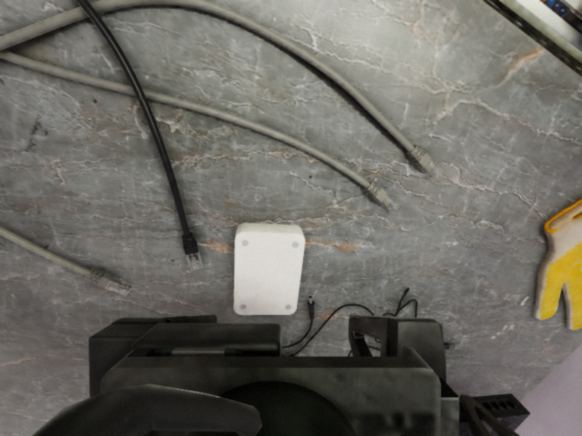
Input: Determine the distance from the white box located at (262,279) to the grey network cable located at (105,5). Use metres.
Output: 0.253 metres.
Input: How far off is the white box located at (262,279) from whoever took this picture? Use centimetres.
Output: 26.6 centimetres.
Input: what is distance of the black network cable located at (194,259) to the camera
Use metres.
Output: 0.258 metres.
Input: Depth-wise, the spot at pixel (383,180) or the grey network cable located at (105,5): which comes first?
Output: The grey network cable located at (105,5).
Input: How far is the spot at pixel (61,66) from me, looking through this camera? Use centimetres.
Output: 19.8 centimetres.
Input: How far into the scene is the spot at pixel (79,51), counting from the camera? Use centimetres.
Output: 19.6 centimetres.
